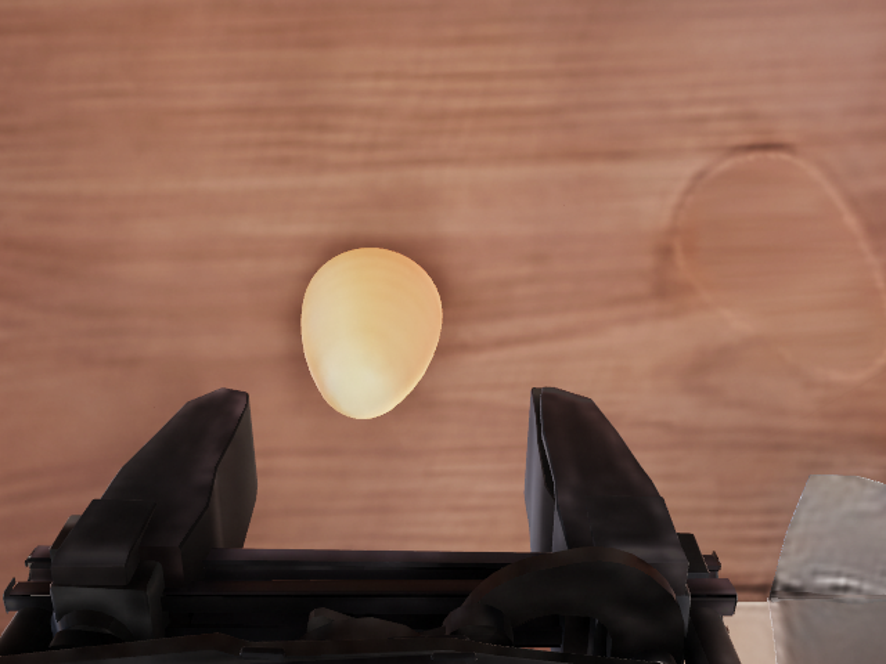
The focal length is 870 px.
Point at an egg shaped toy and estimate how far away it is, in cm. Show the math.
Pixel: (374, 296)
Edges: (301, 333), (439, 333)
Apparent span = 439 - 301 = 138 px
Real span: about 3.2 cm
Depth = focal length * real span / apparent span = 870 * 3.2 / 138 = 20.2 cm
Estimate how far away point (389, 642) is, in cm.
10.2
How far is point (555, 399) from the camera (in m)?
0.153
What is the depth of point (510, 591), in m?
0.108
